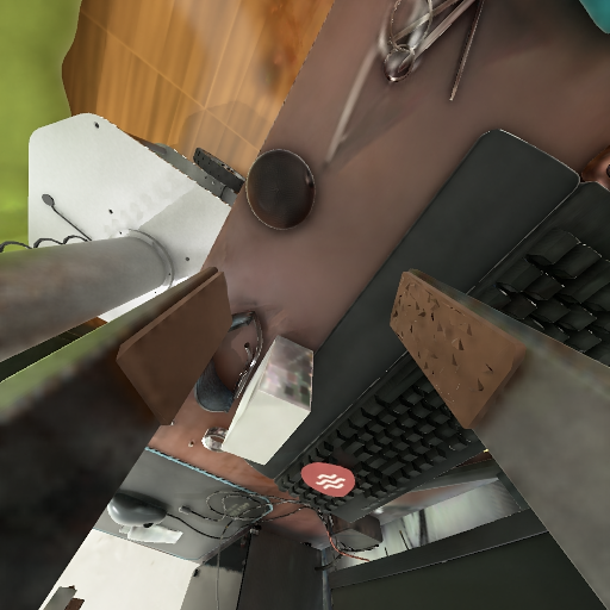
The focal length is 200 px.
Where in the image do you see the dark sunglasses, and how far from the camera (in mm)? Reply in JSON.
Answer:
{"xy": [212, 386], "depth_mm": 239}

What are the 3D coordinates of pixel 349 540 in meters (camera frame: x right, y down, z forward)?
(0.083, 0.438, 0.364)

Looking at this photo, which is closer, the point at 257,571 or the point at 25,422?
the point at 25,422

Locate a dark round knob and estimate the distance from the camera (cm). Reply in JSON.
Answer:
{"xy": [288, 186], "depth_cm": 14.3}

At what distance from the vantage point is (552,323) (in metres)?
0.15

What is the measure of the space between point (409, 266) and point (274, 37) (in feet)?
3.10

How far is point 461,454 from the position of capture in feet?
0.74

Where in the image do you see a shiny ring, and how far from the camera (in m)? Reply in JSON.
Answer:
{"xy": [209, 442], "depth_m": 0.306}

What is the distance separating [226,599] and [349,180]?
2.263ft

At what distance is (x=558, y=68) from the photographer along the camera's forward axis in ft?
0.39

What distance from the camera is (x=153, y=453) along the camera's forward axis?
13.36 inches

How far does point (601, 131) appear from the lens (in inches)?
5.11

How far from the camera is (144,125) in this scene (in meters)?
0.74

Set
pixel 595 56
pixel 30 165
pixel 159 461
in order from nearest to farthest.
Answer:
1. pixel 595 56
2. pixel 159 461
3. pixel 30 165

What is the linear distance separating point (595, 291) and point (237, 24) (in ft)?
3.51

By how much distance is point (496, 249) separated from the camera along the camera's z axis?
0.478 feet

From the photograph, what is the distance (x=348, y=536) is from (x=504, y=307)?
1.556ft

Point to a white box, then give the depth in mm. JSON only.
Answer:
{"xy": [263, 419], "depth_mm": 163}

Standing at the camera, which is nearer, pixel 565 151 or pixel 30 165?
pixel 565 151

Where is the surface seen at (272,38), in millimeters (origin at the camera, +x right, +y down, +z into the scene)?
(-104, -842, 618)

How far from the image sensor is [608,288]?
0.14m

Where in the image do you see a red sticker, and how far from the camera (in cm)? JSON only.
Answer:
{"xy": [328, 478], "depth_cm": 26.9}
